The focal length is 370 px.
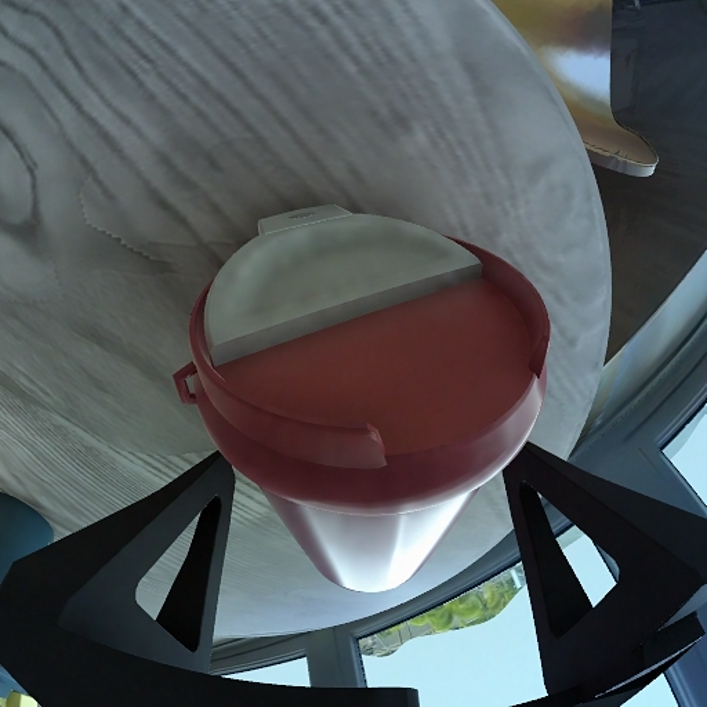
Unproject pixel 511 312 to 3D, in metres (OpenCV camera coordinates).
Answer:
(0.039, -0.010, 0.085)

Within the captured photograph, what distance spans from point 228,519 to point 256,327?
6.8 centimetres

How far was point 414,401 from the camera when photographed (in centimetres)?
6.4

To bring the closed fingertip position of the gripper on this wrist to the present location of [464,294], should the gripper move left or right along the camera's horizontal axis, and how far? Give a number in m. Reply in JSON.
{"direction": "right", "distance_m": 0.024}

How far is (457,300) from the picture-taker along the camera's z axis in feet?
0.294

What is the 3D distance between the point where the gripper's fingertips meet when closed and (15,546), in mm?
234

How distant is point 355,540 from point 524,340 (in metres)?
0.061

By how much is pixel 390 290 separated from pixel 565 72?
530 mm

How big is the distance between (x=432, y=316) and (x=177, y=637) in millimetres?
109

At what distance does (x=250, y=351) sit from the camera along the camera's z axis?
2.94 inches

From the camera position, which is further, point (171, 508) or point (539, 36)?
point (539, 36)

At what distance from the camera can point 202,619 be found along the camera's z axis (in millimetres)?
76

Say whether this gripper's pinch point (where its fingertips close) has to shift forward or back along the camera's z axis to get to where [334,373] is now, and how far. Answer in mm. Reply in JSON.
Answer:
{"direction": "back", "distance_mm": 41}

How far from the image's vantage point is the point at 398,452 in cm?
5.5

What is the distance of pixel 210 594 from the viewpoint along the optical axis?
3.28 inches

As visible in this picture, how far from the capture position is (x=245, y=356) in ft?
0.245

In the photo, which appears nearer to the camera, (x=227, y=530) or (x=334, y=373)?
(x=334, y=373)

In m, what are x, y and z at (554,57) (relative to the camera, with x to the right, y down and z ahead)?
(0.270, -0.398, 0.328)

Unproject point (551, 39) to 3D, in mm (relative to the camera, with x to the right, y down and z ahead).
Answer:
(265, -420, 312)

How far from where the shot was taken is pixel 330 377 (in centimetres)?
6.9

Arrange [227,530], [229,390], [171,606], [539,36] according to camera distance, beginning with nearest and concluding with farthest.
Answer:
[229,390]
[171,606]
[227,530]
[539,36]

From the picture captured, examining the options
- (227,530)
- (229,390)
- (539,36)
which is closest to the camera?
(229,390)

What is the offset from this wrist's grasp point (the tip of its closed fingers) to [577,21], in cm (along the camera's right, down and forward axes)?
(30.8, -49.6, 18.1)

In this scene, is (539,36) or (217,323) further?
(539,36)

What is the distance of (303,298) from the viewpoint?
0.263 feet

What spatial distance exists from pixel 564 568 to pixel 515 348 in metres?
0.066
